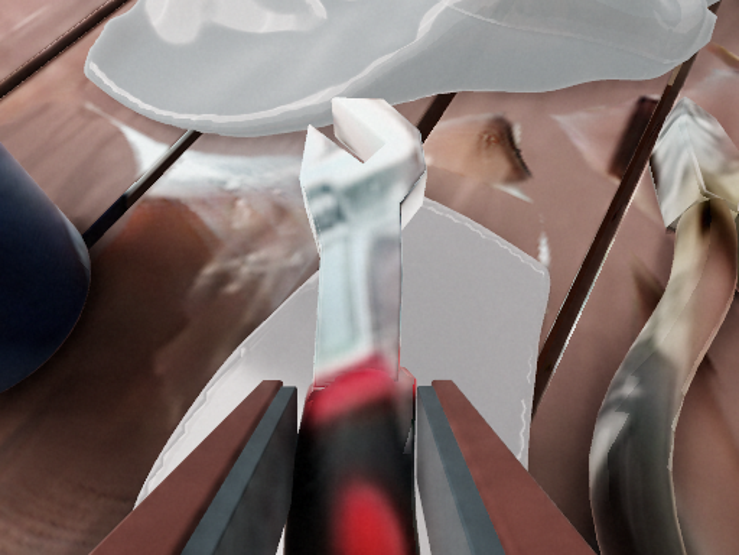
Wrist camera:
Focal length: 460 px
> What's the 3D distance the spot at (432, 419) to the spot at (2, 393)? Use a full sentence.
The distance from the spot at (432, 419) to the spot at (2, 393) is 121 mm.
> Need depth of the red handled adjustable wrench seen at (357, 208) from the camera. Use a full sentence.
In this image, the depth of the red handled adjustable wrench seen at (357, 208) is roughly 104 mm.
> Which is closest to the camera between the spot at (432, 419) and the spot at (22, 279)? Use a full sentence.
Out of the spot at (432, 419) and the spot at (22, 279), closest to the camera is the spot at (432, 419).
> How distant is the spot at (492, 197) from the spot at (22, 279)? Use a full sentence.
Going straight from the spot at (22, 279) to the spot at (492, 197) covers 132 mm.
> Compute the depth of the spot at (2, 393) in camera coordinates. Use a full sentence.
The spot at (2, 393) sits 123 mm from the camera.
